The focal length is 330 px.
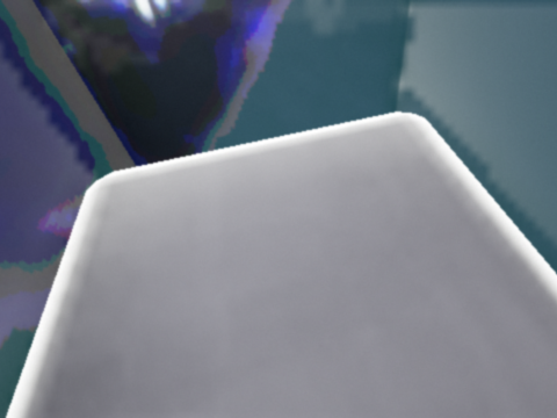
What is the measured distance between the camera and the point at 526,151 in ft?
0.792

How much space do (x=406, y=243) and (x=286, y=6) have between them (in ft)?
0.989

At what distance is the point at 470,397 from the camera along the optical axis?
0.164 meters

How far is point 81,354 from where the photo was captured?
0.215 meters

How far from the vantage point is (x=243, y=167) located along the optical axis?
314 millimetres

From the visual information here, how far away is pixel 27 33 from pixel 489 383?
1.509 ft

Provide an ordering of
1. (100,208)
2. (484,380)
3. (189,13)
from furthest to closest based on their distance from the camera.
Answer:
(189,13) → (100,208) → (484,380)

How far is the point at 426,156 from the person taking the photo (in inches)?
11.30

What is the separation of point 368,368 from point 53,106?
370 mm

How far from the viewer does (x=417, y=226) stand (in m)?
0.239

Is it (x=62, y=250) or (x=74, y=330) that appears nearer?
(x=74, y=330)

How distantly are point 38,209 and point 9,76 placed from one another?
116 mm

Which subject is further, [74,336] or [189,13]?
[189,13]

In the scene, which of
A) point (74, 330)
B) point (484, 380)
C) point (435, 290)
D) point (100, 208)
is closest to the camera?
point (484, 380)

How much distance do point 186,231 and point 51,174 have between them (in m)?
0.151

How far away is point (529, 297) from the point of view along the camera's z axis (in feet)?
0.630

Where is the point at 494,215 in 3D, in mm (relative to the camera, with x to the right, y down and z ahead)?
(163, 5, 240)

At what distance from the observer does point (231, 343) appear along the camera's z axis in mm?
204

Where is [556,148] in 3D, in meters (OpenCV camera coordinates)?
(0.189, -0.041, 0.214)

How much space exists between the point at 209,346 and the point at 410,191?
0.189m

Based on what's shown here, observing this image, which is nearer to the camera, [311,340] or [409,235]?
[311,340]

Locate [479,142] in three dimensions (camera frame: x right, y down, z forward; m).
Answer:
(0.186, -0.062, 0.295)

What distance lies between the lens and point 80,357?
21.4cm
